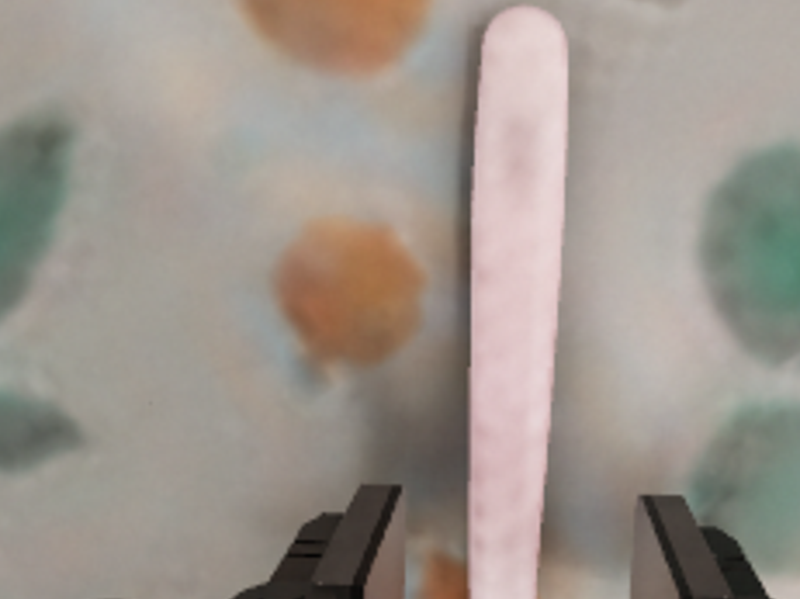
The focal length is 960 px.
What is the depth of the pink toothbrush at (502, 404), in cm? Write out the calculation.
True size: about 1.2 cm
Edges: (471, 403), (549, 406)
Size in the image = sqrt((549 - 471)^2 + (406 - 403)^2) = 78 px
Distance from the camera = focal length * true size / size in the image = 960 * 1.2 / 78 = 14.8 cm
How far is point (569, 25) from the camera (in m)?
0.15
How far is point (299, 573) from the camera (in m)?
0.12
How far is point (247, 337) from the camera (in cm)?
15.4
